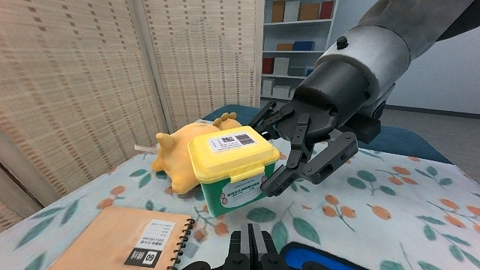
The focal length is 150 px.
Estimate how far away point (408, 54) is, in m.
0.160
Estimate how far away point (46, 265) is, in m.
0.189
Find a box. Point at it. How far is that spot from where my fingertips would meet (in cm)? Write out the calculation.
Where the fingertips would meet: at (250, 241), depth ≈ 11.0 cm
Box: at (226, 182), depth ≈ 14.3 cm
Ahead = object depth - fingertip depth = 14.3 - 11.0 = 3.3 cm
Right of the fingertips ≈ -2.0 cm
Down from the fingertips ≈ -3.2 cm
Total distance = √(ahead² + right² + down²) = √(3.3² + (-2.0)² + (-3.2)²) = 5.0 cm
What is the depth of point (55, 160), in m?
0.374
